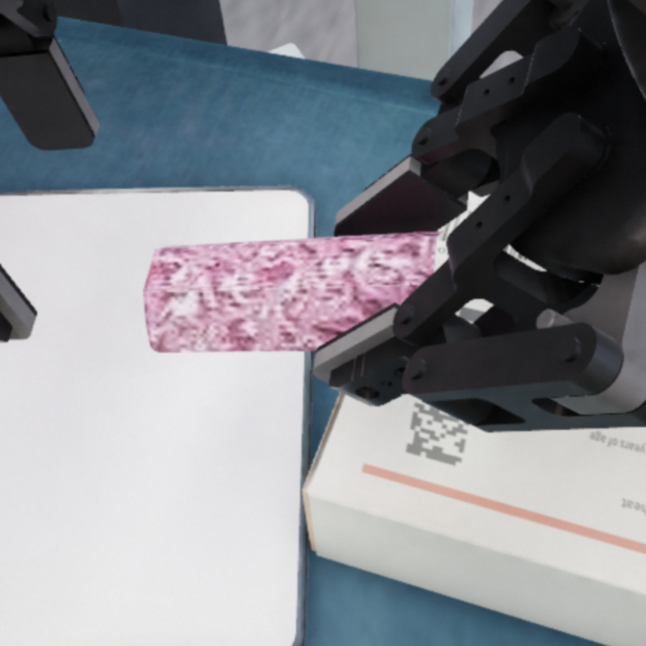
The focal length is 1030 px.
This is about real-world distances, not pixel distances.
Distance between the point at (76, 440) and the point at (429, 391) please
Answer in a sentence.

The direct distance between the point at (76, 440) and the point at (429, 391) works out to 21.8 centimeters.

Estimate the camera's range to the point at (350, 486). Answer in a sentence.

The scene depth at the point at (350, 486) is 34.9 centimeters.

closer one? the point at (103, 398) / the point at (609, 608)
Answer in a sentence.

For the point at (103, 398) versus the point at (609, 608), closer to the camera is the point at (609, 608).

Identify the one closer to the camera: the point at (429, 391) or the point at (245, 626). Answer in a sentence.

From the camera's viewpoint, the closer of the point at (429, 391) and the point at (245, 626) is the point at (429, 391).

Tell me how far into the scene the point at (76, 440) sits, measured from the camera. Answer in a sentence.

The z-distance from the camera to the point at (76, 440) is 40.7 centimeters.

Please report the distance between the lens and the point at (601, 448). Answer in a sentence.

The distance between the lens and the point at (601, 448) is 35.2 centimeters.

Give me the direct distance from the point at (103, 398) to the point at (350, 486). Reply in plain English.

Straight-line distance, the point at (103, 398) to the point at (350, 486): 12.2 centimeters.

